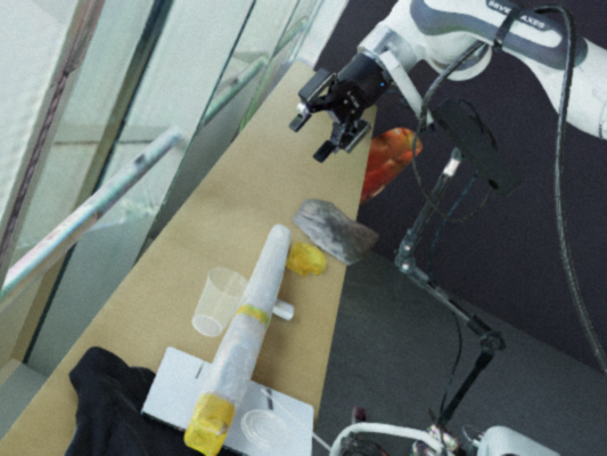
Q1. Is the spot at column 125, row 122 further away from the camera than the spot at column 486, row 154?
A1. Yep

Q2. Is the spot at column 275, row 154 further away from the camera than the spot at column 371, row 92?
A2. Yep

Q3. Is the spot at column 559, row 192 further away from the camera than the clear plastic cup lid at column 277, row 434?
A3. Nope

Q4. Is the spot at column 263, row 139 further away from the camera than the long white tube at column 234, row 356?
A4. Yep

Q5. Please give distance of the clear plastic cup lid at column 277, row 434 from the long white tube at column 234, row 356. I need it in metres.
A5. 0.16

